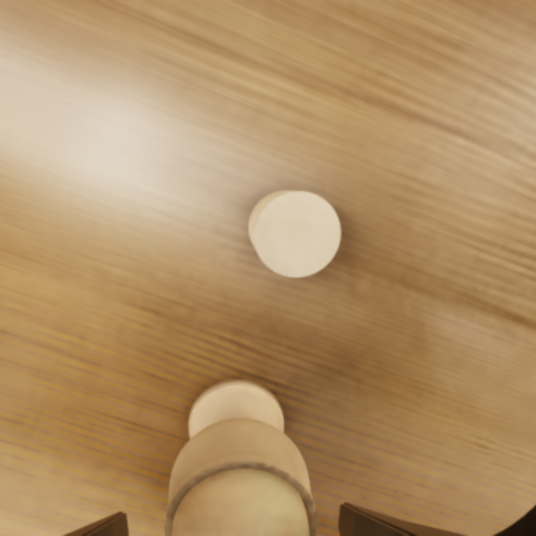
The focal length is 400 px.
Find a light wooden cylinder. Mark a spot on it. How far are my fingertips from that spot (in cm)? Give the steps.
Where the fingertips would meet: at (234, 518), depth ≈ 14.1 cm
Light wooden cylinder: at (304, 220), depth ≈ 13.1 cm
Ahead = object depth - fingertip depth = 13.1 - 14.1 = -1.0 cm
Right of the fingertips ≈ 2.3 cm
Down from the fingertips ≈ -10.4 cm
Straight-line distance = √(ahead² + right² + down²) = √((-1.0)² + 2.3² + (-10.4)²) = 10.7 cm
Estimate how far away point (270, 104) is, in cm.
15.2
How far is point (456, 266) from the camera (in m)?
0.17
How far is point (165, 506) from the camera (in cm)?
18.4
